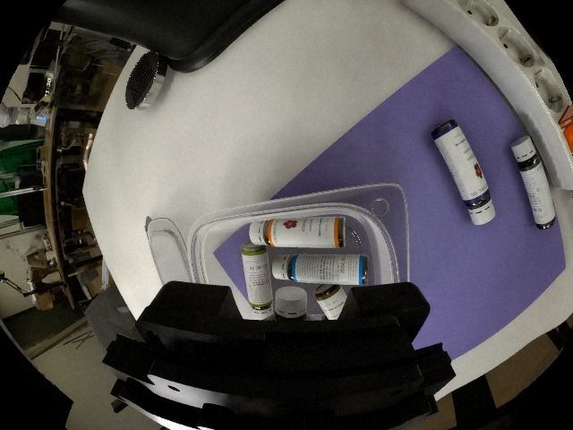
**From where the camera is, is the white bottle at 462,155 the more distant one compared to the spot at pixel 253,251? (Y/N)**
N.

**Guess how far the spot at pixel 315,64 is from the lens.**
6.1 inches.

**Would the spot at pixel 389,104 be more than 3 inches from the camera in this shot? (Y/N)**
Y.

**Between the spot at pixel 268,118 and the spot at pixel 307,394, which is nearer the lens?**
The spot at pixel 307,394.

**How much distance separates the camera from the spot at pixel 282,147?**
7.0 inches.

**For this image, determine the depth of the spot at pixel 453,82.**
4.4 inches.

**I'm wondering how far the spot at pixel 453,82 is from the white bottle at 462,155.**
2.8 inches.

